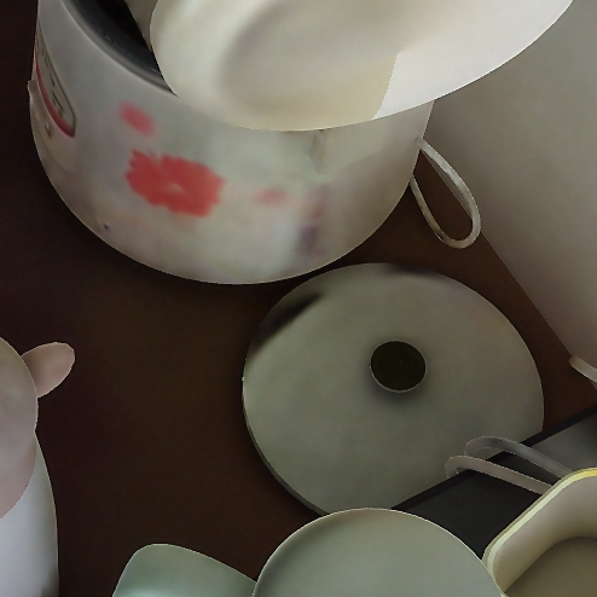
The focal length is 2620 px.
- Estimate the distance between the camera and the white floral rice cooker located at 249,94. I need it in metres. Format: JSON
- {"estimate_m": 1.4}
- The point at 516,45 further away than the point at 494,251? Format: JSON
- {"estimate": false}
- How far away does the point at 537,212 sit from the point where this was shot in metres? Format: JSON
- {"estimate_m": 1.7}
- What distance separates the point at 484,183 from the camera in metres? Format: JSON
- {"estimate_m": 1.8}
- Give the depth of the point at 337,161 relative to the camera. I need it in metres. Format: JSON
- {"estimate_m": 1.5}
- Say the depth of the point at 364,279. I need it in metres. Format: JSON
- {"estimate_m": 1.7}
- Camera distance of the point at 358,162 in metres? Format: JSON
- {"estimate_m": 1.6}
